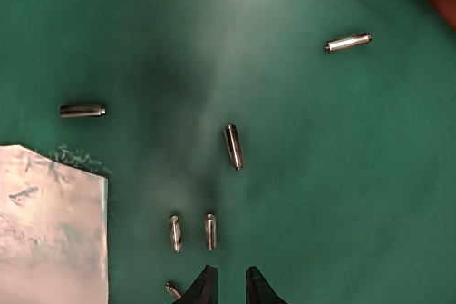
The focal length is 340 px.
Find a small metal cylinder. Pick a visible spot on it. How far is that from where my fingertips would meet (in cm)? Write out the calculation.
Where the fingertips would meet: at (229, 264), depth ≈ 13.6 cm
Small metal cylinder: at (232, 146), depth ≈ 15.0 cm
Ahead = object depth - fingertip depth = 15.0 - 13.6 = 1.4 cm
Right of the fingertips ≈ 0.1 cm
Down from the fingertips ≈ -4.8 cm
Distance = √(ahead² + right² + down²) = √(1.4² + 0.1² + (-4.8)²) = 5.0 cm
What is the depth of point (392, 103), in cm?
15.3
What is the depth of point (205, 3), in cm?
13.0
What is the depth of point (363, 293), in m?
0.209
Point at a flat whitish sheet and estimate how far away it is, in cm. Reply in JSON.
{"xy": [33, 266], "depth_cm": 17.8}
